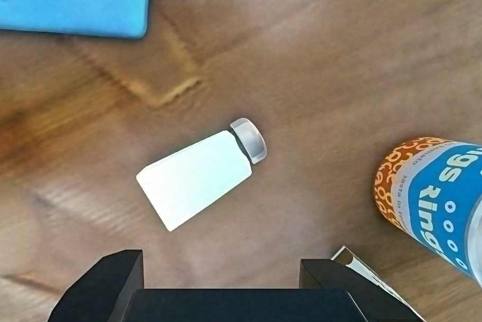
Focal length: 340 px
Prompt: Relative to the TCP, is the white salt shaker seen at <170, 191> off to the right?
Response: No.

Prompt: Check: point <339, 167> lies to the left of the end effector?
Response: No.

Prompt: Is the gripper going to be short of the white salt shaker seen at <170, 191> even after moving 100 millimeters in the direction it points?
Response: No.

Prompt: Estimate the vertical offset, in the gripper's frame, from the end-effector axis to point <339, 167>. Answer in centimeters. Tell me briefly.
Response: Move the gripper 1.2 centimeters up.

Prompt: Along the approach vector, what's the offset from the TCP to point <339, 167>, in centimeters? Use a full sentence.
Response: The forward offset of point <339, 167> from the gripper's fingertips along the tool axis is 10.8 centimeters.

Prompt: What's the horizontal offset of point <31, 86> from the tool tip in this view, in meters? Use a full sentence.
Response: Measured sideways from the fingers, the position of point <31, 86> is 0.116 meters to the left.

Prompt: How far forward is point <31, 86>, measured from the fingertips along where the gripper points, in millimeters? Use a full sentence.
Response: The forward distance from the fingertips along the tool axis to point <31, 86> is 111 millimeters.

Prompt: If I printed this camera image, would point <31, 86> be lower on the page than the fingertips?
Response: No.

